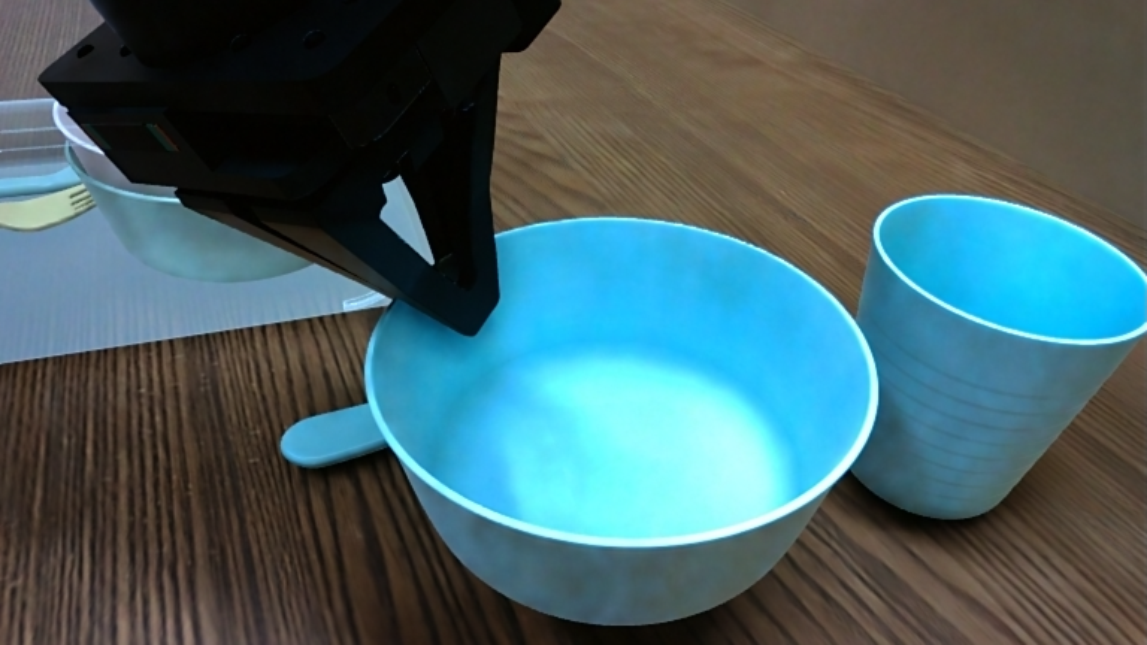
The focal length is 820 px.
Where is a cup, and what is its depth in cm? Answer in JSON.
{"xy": [984, 385], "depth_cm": 21.9}
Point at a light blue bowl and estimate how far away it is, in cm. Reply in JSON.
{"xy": [529, 439], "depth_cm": 23.2}
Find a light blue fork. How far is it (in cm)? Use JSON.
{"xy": [308, 447], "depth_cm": 26.2}
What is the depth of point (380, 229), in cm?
17.7
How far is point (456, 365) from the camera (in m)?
0.233
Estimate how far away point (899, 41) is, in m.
0.558
